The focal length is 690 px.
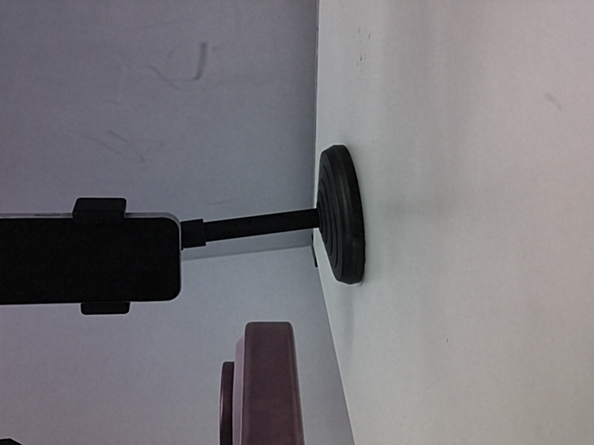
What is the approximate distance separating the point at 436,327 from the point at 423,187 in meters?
0.071

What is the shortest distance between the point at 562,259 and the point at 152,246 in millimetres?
354

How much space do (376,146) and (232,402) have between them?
0.355m

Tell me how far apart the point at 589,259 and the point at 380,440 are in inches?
15.60

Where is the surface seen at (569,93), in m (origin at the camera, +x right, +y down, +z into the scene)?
(0.075, -0.036, 0.192)

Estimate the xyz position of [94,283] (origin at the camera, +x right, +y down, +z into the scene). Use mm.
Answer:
(-150, 45, 515)

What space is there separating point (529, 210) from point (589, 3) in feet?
0.235

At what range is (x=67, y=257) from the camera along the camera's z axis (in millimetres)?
503

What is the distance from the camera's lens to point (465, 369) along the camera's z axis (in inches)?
12.35

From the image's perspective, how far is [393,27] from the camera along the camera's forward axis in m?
0.369

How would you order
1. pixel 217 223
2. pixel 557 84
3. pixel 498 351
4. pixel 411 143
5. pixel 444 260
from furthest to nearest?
pixel 217 223, pixel 411 143, pixel 444 260, pixel 498 351, pixel 557 84

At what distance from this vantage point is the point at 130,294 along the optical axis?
523mm

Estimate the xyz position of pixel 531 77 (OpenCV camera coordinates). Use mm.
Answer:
(72, -45, 214)

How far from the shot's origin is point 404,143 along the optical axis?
37.4 cm

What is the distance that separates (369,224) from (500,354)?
23.5 centimetres

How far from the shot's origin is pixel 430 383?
0.377m

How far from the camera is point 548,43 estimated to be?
0.658 feet

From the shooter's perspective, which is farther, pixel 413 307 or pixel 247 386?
pixel 413 307

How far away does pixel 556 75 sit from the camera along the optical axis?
0.198 meters

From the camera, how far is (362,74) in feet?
1.509

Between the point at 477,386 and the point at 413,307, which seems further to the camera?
the point at 413,307

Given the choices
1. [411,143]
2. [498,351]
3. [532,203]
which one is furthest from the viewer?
[411,143]

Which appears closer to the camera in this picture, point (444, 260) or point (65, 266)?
point (444, 260)
